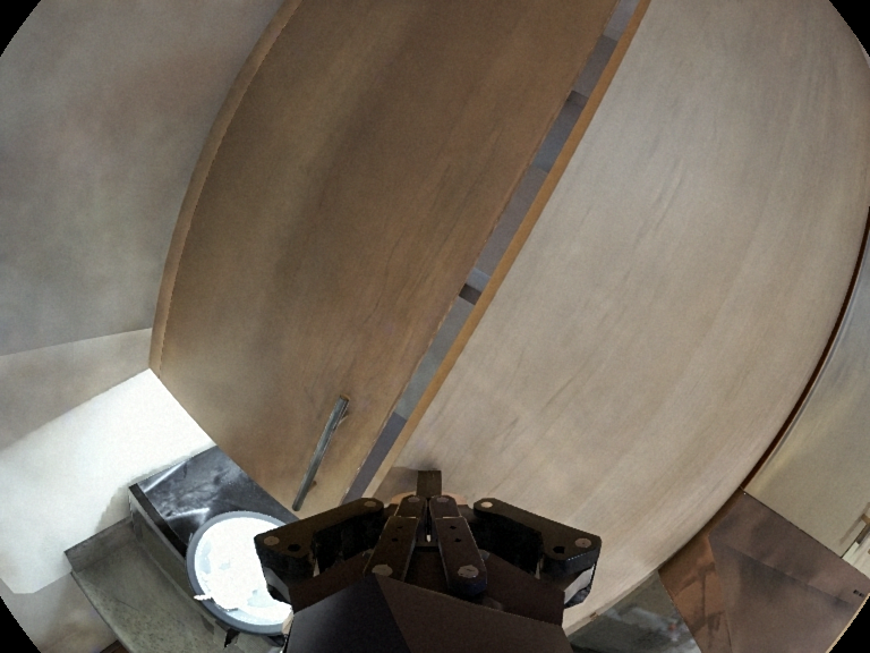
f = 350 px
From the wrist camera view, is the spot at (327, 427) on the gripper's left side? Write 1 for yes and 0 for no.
1

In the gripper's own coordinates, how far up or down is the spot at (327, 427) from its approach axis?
0.7 in down

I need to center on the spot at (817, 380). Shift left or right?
Right

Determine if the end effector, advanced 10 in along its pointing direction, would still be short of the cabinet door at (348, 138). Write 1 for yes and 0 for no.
0

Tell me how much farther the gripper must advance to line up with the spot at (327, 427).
6.7 in

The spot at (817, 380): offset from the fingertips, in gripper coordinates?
17.0 in to the right, 1.2 in up, 1.4 in forward

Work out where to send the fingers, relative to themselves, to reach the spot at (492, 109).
2.3 in to the right, 11.9 in up, 4.2 in forward

